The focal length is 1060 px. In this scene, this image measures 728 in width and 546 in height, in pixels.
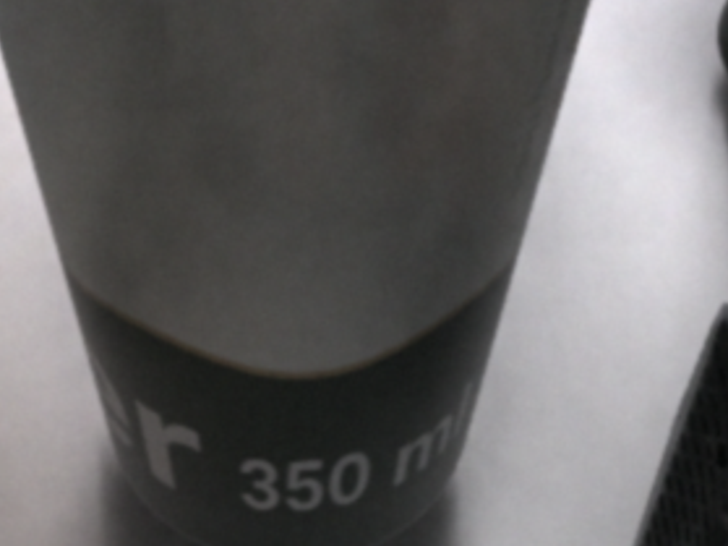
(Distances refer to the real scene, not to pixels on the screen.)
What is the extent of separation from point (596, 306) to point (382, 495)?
0.068 meters

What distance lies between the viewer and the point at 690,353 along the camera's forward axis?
0.187 m

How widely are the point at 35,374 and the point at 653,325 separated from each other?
10.6 cm

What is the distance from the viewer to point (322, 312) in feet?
0.330

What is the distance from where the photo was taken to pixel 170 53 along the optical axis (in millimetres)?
76

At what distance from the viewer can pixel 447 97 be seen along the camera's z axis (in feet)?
0.273

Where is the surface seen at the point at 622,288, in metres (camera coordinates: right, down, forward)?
(0.045, 0.003, 0.194)

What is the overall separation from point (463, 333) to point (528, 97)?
3.4cm

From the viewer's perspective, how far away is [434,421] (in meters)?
0.131

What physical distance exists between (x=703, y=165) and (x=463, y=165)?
13.4cm

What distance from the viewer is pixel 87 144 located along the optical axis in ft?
0.290

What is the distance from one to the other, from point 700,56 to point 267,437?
15.1 centimetres

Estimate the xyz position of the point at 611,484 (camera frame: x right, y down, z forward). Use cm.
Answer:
(3.8, 3.3, 17.1)

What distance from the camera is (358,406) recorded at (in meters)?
0.117

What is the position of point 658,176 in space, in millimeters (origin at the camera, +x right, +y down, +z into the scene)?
(55, -18, 211)

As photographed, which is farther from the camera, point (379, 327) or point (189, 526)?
point (189, 526)

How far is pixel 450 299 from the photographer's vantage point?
4.28 inches

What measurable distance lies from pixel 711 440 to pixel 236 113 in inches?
2.13

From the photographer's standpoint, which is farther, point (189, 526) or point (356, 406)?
point (189, 526)

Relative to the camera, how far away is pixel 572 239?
200 mm
